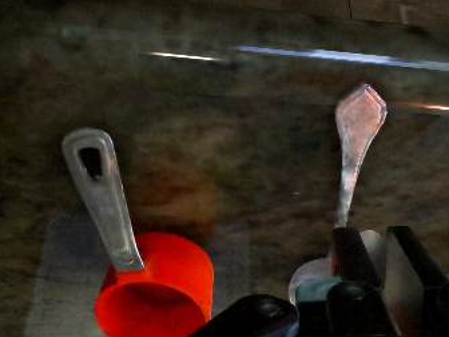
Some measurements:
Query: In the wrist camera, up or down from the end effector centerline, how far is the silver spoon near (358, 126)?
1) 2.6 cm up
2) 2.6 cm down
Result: 1)
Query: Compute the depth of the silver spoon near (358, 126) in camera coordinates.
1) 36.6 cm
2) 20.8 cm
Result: 2)
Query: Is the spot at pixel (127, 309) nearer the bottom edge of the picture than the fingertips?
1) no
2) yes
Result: 2)
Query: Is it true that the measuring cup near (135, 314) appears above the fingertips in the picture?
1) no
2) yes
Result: 1)
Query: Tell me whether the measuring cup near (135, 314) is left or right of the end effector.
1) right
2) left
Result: 2)
